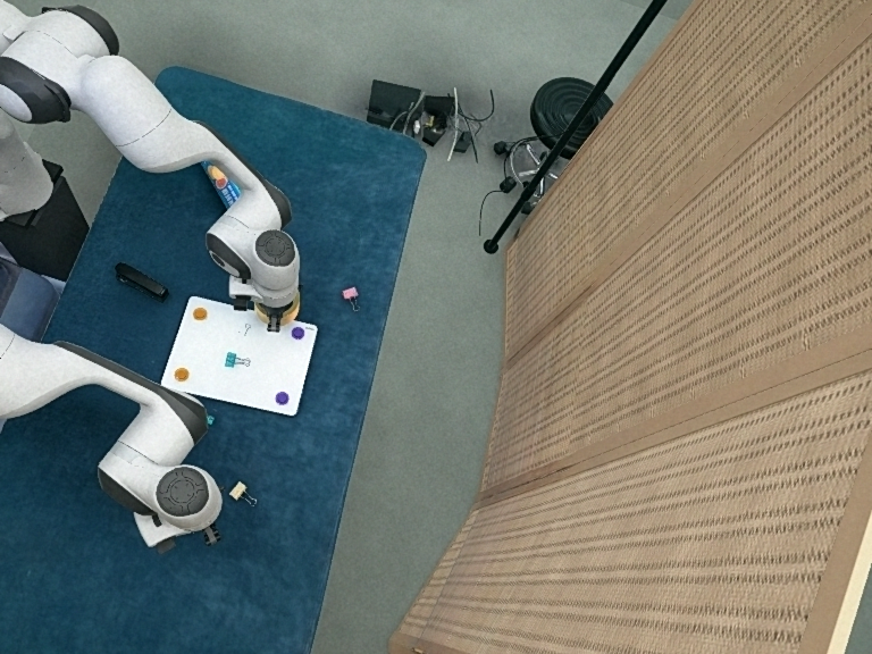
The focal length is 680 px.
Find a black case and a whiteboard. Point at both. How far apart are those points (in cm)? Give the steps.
Black case: at (382, 101), depth ≈ 272.3 cm
Whiteboard: at (196, 355), depth ≈ 149.8 cm
Gap in the image plane ≈ 102.2 cm
Depth gap = 272.3 − 149.8 = 122.5 cm
Total distance = √(gap in the image plane² + depth gap²) = √(102.2² + 122.5²) = 159.5 cm
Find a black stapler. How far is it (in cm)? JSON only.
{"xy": [141, 281], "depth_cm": 148.3}
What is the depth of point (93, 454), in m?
1.386
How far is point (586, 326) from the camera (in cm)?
175.2
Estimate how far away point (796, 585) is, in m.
0.664
